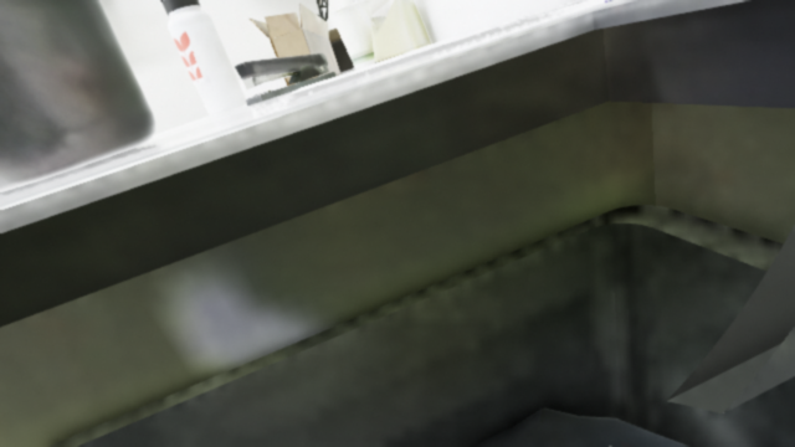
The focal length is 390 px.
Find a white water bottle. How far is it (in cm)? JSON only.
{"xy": [201, 54], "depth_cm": 84.1}
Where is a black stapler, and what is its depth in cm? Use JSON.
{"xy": [312, 66], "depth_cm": 64.7}
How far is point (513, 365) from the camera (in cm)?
33.5
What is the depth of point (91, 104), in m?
0.263
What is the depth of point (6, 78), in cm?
22.6
